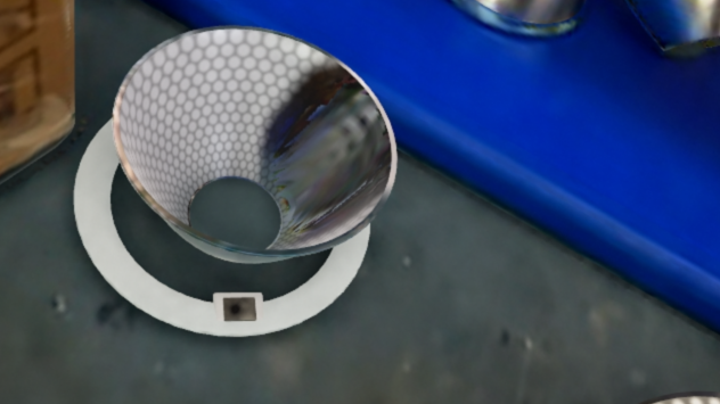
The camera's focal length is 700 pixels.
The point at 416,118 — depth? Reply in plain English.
Around 239 millimetres.
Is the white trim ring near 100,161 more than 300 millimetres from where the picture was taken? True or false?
false
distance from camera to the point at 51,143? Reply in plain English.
Around 208 millimetres.
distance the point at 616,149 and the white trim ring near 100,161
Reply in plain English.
Approximately 179 millimetres.
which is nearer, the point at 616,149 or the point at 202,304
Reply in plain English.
Looks like the point at 202,304.
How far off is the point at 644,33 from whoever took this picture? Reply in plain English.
The camera is 297 millimetres from the point at 644,33.
